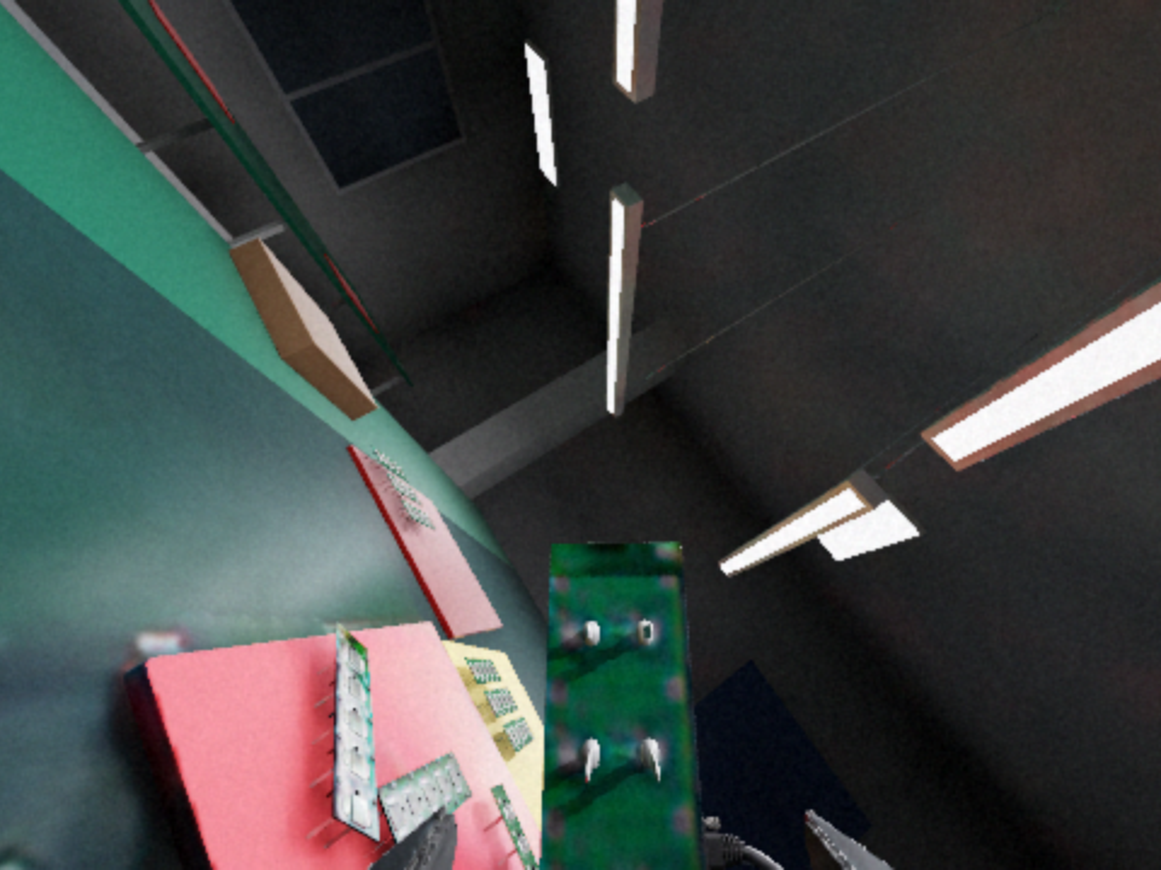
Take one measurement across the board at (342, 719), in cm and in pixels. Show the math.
True size ≈ 14.4 cm
Edges: (342, 626), (342, 838)
Size in the image = 838 - 626 = 212 px
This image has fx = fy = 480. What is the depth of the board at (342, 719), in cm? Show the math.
Distance = focal length · true size / size in the image = 480 · 14.4 / 212 = 32.6 cm
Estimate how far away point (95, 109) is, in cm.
68.2
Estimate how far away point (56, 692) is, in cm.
20.5
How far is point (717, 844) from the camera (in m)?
0.202
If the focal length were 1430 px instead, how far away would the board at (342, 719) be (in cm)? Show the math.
Distance = focal length · true size / size in the image = 1430 · 14.4 / 212 = 97.1 cm
